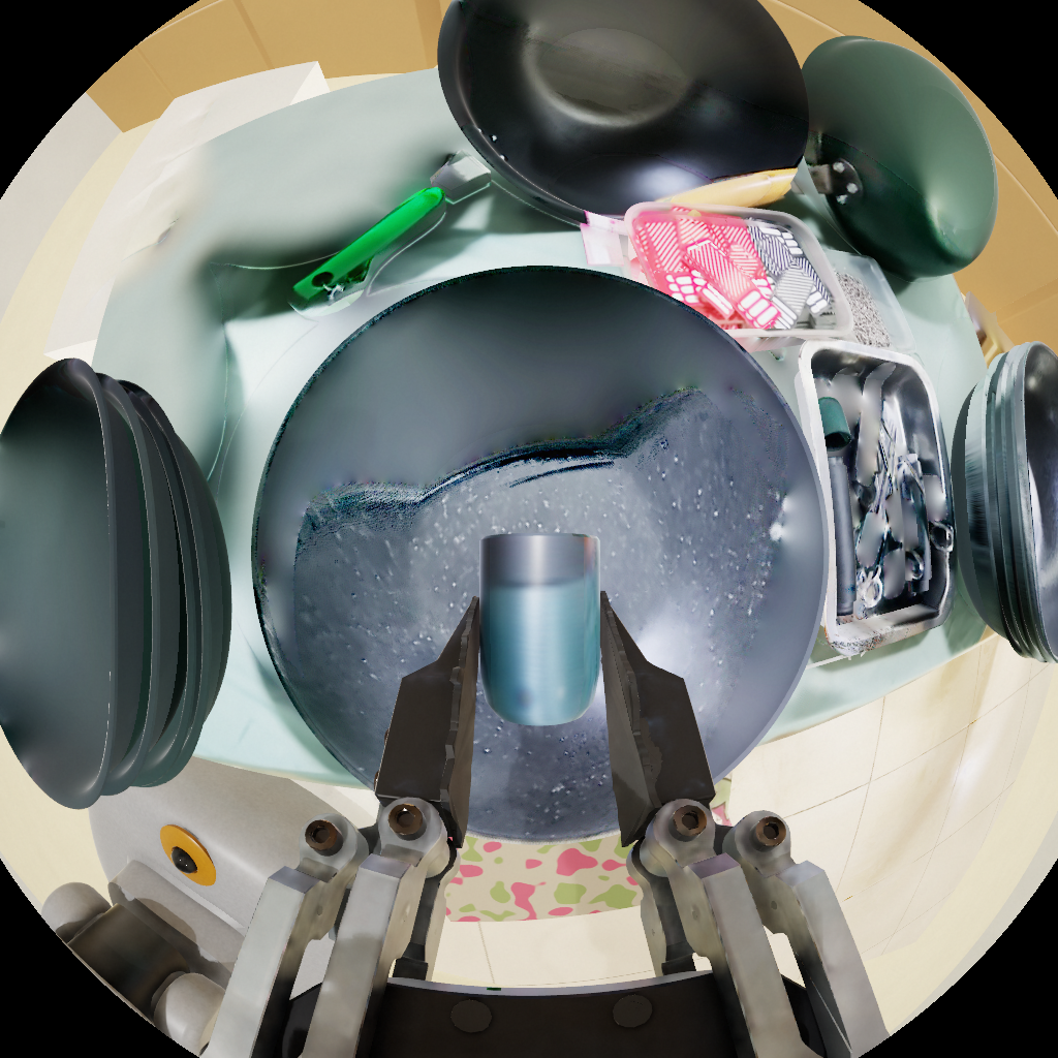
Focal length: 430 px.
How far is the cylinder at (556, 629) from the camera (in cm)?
10.0
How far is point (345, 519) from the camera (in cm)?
25.7
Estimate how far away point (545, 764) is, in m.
0.246
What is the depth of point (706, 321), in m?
0.210
